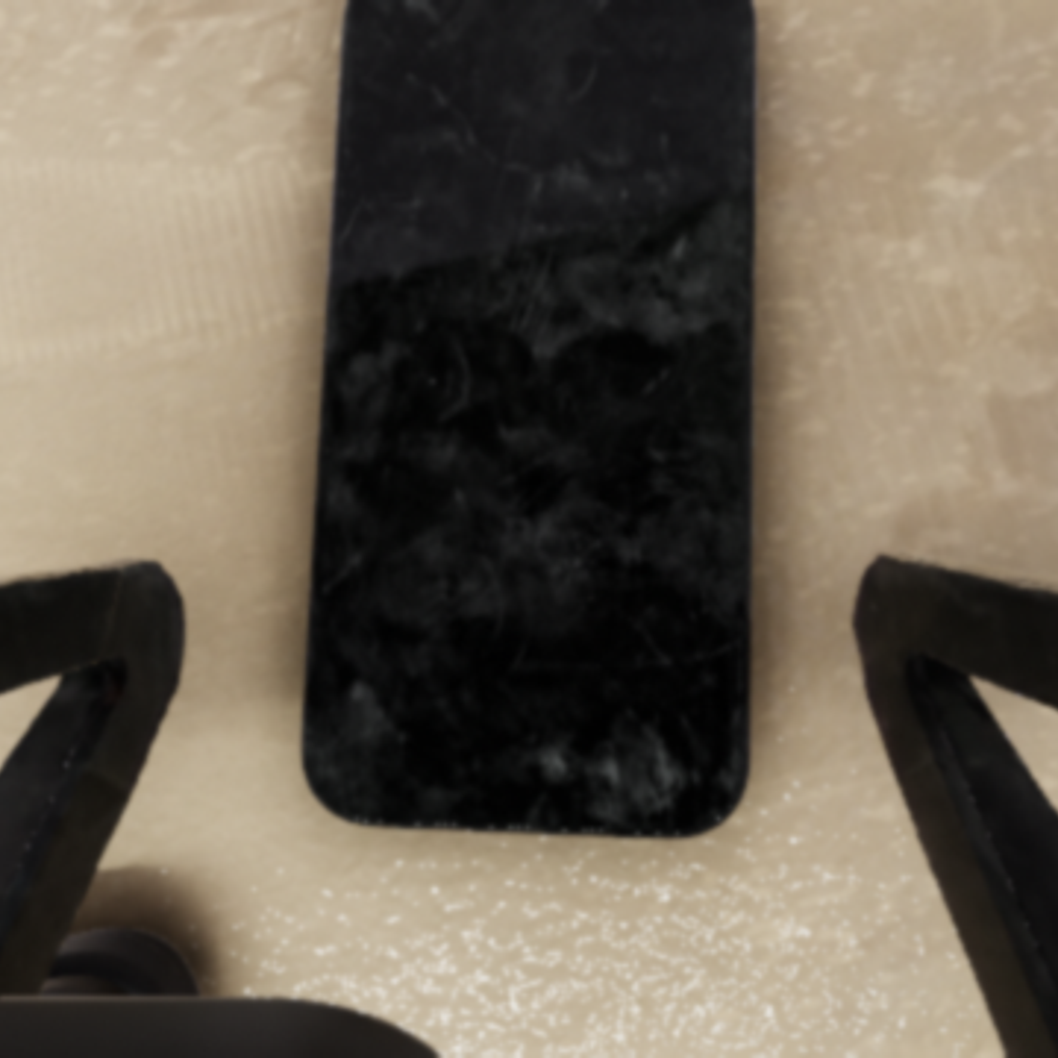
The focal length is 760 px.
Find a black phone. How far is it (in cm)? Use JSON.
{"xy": [580, 163], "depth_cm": 12.6}
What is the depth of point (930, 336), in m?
0.135
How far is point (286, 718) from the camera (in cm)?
12.8
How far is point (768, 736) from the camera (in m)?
0.128
